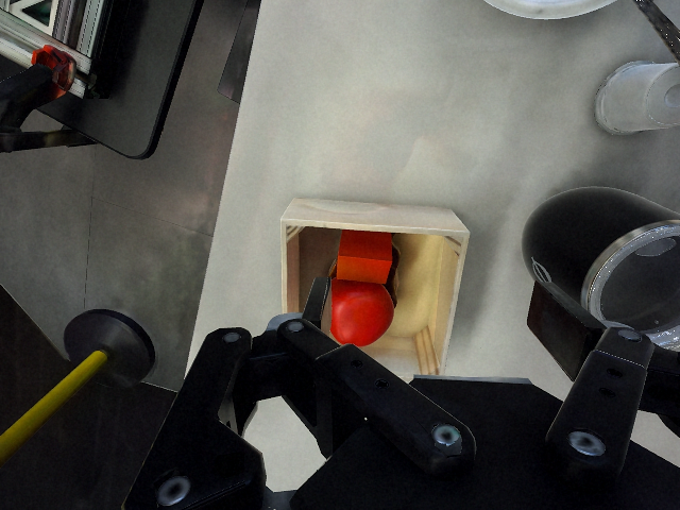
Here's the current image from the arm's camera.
How far off is the black tumbler at (x=570, y=245) from whoever took this picture, in centimeters? A rough figure will do.
23 centimeters
How far off is the small white cup at (x=643, y=98) from whoever took this picture, in centimeters? A rough figure will do.
23 centimeters
How far off is the surface at (x=81, y=223) from whoever took this picture, in centimeters? A rough figure will do.
127 centimeters
How far off is the surface at (x=335, y=133) from whoever took this picture, in centimeters? A rough figure will do.
29 centimeters
How far off is the surface at (x=147, y=288) from whoever took this picture, in centimeters? A rough figure will do.
135 centimeters
How far off is the surface at (x=197, y=406) from whoever took this picture, in centimeters? A rough figure will do.
8 centimeters
Relative to the surface at (x=316, y=428), how far back does the surface at (x=140, y=119) sit, in centimeters? A rough figure will do.
28 centimeters
